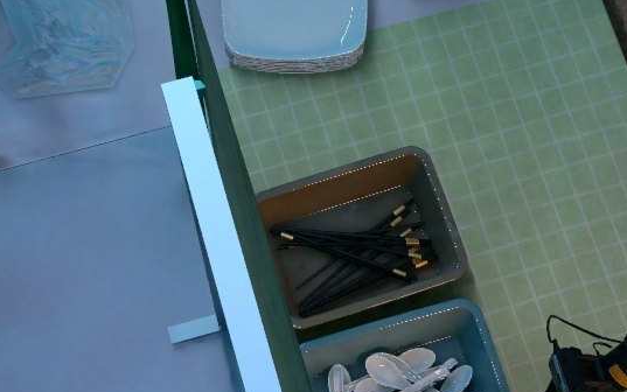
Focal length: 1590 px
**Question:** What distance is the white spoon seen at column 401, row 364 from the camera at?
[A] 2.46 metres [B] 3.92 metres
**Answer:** A

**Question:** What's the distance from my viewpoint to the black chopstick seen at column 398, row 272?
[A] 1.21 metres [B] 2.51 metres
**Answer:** B

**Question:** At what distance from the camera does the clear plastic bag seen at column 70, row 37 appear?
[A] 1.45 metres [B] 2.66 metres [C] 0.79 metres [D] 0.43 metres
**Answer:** B

